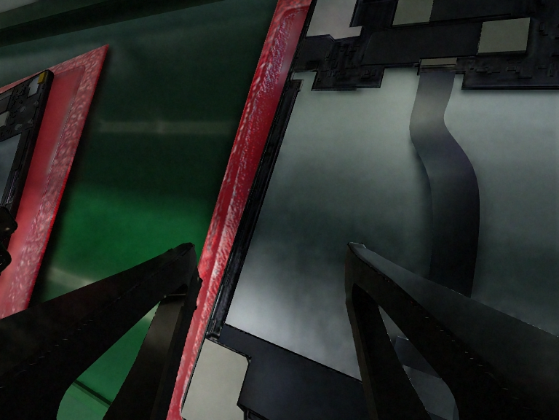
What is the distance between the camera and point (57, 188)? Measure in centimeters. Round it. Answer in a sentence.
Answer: The distance between the camera and point (57, 188) comes out to 24 cm.
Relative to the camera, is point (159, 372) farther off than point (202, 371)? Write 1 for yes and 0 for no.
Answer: 0
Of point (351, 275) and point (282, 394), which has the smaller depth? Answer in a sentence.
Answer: Between point (351, 275) and point (282, 394), the one more in the foreground is point (351, 275).
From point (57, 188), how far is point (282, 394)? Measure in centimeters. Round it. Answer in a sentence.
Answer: Measured point to point, point (57, 188) and point (282, 394) are 23 cm apart.
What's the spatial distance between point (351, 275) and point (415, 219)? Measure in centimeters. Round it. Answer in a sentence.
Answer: The vector from point (351, 275) to point (415, 219) has a length of 5 cm.
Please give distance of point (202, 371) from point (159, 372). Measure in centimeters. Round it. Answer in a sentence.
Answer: In the real scene, point (202, 371) and point (159, 372) are separated by 7 cm, point to point.
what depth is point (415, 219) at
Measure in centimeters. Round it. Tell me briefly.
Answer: From the lens, point (415, 219) is about 12 cm away.
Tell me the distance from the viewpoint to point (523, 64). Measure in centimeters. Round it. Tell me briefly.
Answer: The distance between the lens and point (523, 64) is 12 cm.
